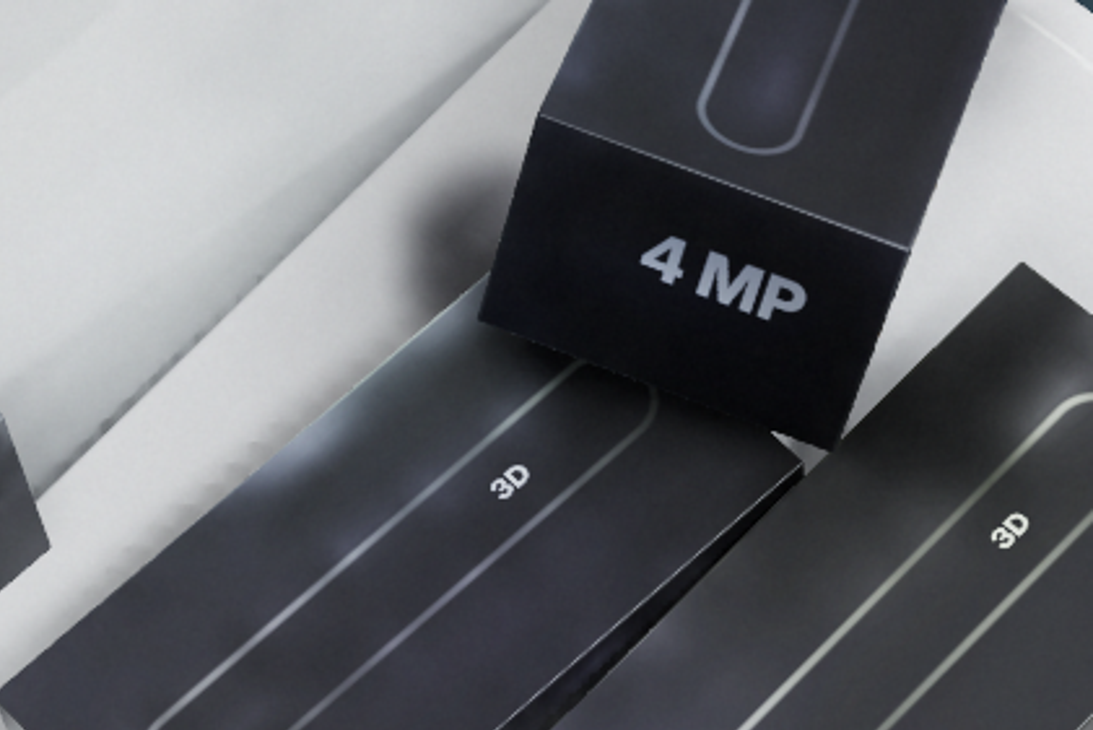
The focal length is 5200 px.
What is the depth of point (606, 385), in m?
1.376
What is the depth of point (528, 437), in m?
1.372
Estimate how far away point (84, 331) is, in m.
1.458
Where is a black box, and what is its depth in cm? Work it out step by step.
Location: (725, 131)
Edge pixels: (548, 88), (921, 228)
Apparent size = √((921 − 548)² + (228 − 88)²) = 398 px
Real size ≈ 10.1 cm
Distance from the camera = focal length × real size / apparent size = 5200 × 10.1 / 398 = 132.0 cm
